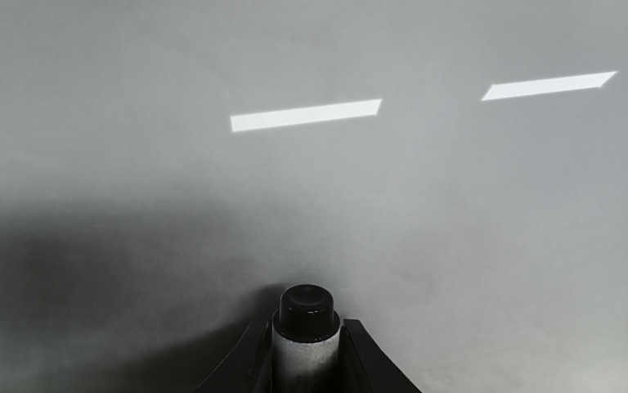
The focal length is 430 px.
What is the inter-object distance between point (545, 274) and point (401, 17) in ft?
0.312

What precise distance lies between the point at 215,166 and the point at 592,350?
15.1 cm

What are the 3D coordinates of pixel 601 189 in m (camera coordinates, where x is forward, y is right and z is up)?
(0.134, 0.090, 0.002)

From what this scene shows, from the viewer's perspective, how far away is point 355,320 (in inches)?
4.54

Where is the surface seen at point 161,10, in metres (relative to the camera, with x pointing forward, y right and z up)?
(0.092, -0.033, 0.040)

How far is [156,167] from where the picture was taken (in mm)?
103

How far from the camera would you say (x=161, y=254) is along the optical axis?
0.110 m

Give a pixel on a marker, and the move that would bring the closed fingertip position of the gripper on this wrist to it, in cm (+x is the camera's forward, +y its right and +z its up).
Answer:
(312, 346), offset (-2.3, 0.2, 0.8)

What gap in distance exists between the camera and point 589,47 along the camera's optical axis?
0.385 ft

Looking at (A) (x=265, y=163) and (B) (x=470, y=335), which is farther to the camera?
(B) (x=470, y=335)

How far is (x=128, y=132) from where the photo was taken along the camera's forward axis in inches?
3.90

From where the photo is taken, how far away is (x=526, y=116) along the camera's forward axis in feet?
0.394

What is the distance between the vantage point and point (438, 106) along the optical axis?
0.372 ft

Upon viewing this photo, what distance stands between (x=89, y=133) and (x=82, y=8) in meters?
0.026

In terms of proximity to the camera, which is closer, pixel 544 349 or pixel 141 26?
pixel 141 26

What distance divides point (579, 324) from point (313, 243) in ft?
0.343

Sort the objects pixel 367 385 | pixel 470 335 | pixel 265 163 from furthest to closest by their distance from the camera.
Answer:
pixel 470 335, pixel 265 163, pixel 367 385

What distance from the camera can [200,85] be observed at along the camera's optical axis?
0.099 m
